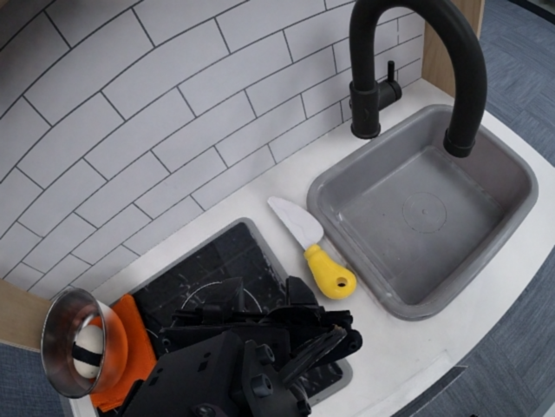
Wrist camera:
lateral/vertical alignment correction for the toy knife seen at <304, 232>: 1.4 inches right; 1.0 inches up.
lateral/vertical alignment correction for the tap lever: 5.7 inches right; 6.9 inches up.
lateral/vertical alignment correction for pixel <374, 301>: 3.6 inches right; 1.0 inches down.
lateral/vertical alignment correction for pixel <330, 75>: 2.6 inches right; 7.3 inches up.
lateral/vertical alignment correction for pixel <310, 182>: 1.8 inches right; 2.8 inches up.
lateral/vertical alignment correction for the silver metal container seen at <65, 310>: 9.3 inches left; 2.7 inches down.
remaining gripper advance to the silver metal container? Roughly 2.1 inches.
